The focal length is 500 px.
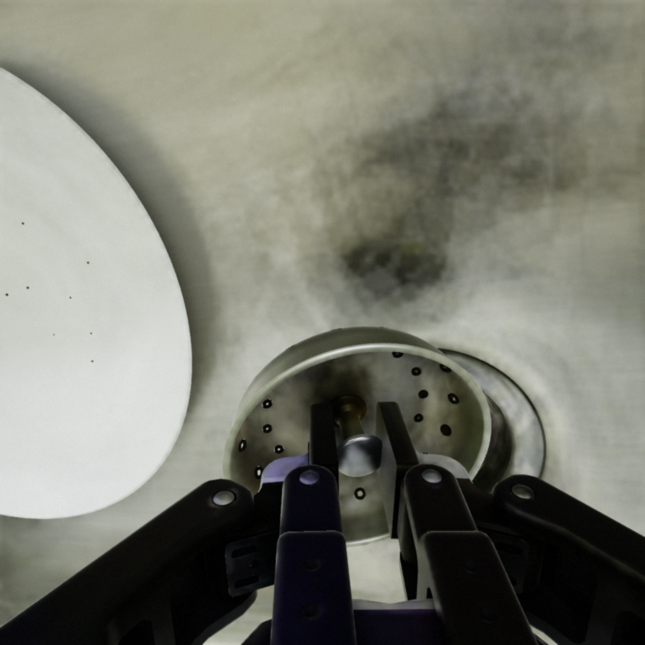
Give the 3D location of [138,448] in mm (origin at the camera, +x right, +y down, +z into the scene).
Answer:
(-92, 63, 248)

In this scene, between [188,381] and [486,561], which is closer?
[486,561]

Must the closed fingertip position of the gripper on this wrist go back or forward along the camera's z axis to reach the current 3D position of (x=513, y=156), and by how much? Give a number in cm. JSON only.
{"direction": "forward", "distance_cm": 3.0}

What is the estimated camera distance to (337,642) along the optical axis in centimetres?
6.8

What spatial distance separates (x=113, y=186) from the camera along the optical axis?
0.638ft

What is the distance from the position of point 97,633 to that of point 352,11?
19.3 cm

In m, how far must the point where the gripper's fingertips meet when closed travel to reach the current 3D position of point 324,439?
0.028

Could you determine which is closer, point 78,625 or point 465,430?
point 78,625

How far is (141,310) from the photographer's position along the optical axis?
224 millimetres

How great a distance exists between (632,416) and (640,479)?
0.033 m

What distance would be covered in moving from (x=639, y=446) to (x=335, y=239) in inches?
6.44

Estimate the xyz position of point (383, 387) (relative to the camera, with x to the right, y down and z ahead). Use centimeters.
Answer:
(2.0, 2.1, 16.0)

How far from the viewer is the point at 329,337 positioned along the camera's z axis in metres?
0.132

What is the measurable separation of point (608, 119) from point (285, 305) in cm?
14.5

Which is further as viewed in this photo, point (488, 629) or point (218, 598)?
point (218, 598)

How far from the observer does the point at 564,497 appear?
0.103 m

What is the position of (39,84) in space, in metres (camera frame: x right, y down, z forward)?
(-0.118, -0.099, 0.206)

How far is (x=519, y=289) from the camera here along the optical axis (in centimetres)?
20.6

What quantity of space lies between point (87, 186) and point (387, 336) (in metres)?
0.147

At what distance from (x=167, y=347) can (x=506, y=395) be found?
0.156m

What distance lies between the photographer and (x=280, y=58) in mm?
187

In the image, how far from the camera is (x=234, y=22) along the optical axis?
7.27 inches

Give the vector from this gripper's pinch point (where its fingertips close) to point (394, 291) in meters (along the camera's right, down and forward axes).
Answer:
(0.020, -0.048, 0.060)

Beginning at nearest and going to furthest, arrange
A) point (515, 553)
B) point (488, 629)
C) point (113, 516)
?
1. point (488, 629)
2. point (515, 553)
3. point (113, 516)

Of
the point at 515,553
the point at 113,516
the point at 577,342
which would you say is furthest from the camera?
the point at 113,516

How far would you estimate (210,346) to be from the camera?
0.242 m

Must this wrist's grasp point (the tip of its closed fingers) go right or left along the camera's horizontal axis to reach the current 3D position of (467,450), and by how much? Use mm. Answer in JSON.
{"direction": "right", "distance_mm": 35}
